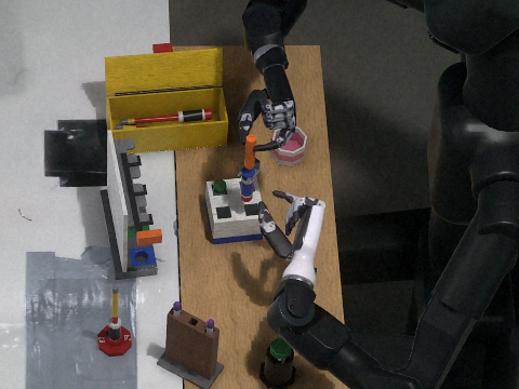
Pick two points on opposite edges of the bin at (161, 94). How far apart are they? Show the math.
Actual size ≈ 21.3 cm
Edge pixels: (105, 101), (222, 92)
Size in the image = √((222 - 105)² + (101 - 92)²) = 117 px
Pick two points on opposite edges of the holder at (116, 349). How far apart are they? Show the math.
Actual size ≈ 5.5 cm
Edge pixels: (98, 340), (130, 340)
Size in the image = 130 - 98 = 32 px
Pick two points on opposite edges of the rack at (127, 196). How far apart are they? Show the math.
Actual size ≈ 24.2 cm
Edge pixels: (116, 140), (142, 276)
Size in the image = √((142 - 116)² + (276 - 140)²) = 138 px
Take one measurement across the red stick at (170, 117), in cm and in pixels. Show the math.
Actual size ≈ 16.9 cm
Edge pixels: (120, 122), (211, 113)
Size in the image = √((211 - 120)² + (122 - 113)²) = 91 px
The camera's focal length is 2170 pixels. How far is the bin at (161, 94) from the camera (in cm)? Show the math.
Distance = focal length · actual size / size in the image = 2170 · 21.3 / 117 = 395.1 cm
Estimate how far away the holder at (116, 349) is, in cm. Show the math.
Distance = focal length · actual size / size in the image = 2170 · 5.5 / 32 = 373.0 cm
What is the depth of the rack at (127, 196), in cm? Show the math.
Distance = focal length · actual size / size in the image = 2170 · 24.2 / 138 = 380.5 cm
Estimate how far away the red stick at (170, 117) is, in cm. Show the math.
Distance = focal length · actual size / size in the image = 2170 · 16.9 / 91 = 403.0 cm
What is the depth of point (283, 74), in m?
3.624
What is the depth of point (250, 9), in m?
3.718
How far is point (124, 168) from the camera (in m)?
3.716
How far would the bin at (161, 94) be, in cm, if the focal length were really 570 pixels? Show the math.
Distance = focal length · actual size / size in the image = 570 · 21.3 / 117 = 103.8 cm
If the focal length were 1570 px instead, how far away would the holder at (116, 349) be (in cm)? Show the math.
Distance = focal length · actual size / size in the image = 1570 · 5.5 / 32 = 269.8 cm
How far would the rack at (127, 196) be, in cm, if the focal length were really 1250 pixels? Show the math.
Distance = focal length · actual size / size in the image = 1250 · 24.2 / 138 = 219.2 cm
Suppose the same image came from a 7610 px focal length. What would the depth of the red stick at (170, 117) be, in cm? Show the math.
Distance = focal length · actual size / size in the image = 7610 · 16.9 / 91 = 1413.3 cm
